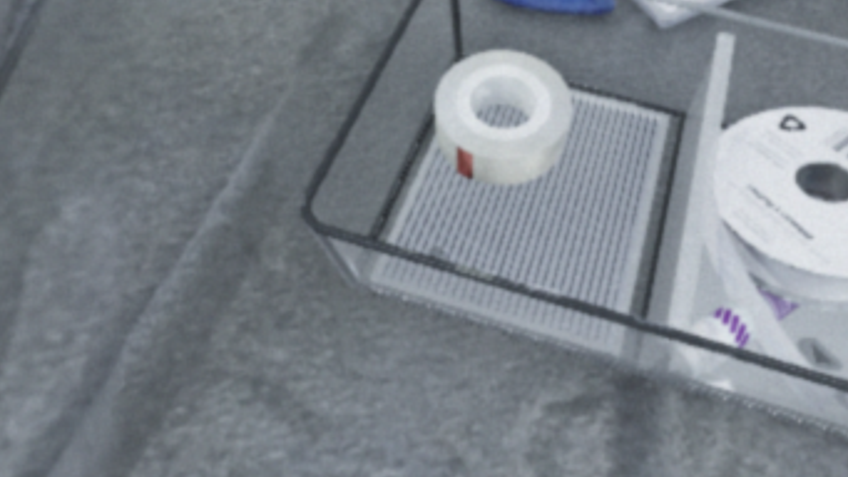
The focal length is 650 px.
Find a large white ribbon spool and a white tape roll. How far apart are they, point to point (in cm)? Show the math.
Large white ribbon spool: at (794, 239), depth ≈ 21.1 cm
White tape roll: at (468, 95), depth ≈ 25.0 cm
Difference across the image ≈ 12.1 cm
Depth difference = 25.0 − 21.1 = 3.9 cm
Total distance = √(difference across the image² + depth difference²) = √(12.1² + 3.9²) = 12.7 cm
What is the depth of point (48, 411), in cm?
20.2
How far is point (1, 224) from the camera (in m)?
0.233
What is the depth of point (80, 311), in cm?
21.9
